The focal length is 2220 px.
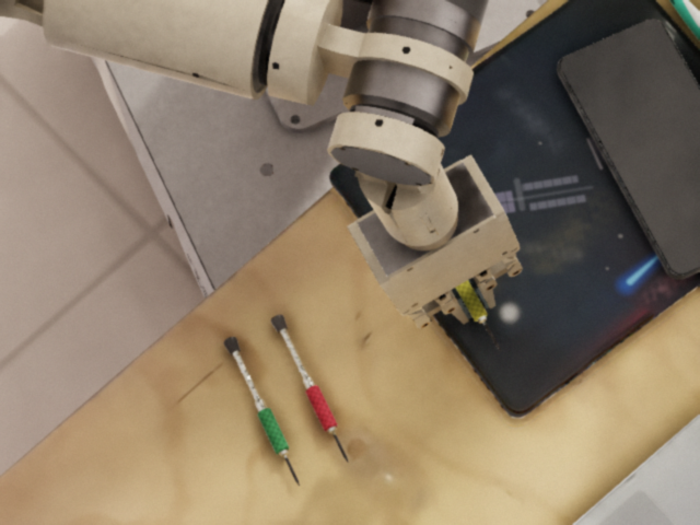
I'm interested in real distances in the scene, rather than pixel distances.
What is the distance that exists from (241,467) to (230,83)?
370 mm

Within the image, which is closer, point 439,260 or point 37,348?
point 439,260

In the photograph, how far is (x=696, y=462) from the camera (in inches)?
55.07

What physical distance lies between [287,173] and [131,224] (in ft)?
1.172

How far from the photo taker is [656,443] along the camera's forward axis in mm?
1422

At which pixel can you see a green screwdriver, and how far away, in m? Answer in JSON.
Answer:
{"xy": [266, 417], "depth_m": 1.428}

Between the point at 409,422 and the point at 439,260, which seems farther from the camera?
the point at 409,422

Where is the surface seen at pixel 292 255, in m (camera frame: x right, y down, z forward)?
(-0.038, -0.005, 1.474)

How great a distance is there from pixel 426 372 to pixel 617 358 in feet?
0.408

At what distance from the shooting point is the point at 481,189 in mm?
1247

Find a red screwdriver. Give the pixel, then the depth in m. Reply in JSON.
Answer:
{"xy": [318, 399], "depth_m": 1.430}

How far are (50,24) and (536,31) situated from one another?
473mm

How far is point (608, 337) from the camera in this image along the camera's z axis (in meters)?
1.443

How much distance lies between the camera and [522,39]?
59.67 inches

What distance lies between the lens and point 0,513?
1423 millimetres

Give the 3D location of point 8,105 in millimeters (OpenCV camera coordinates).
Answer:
(-359, -165, 2339)

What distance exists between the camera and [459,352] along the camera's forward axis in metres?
1.447

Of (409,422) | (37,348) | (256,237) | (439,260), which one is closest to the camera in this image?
(439,260)

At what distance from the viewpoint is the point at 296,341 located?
57.24 inches
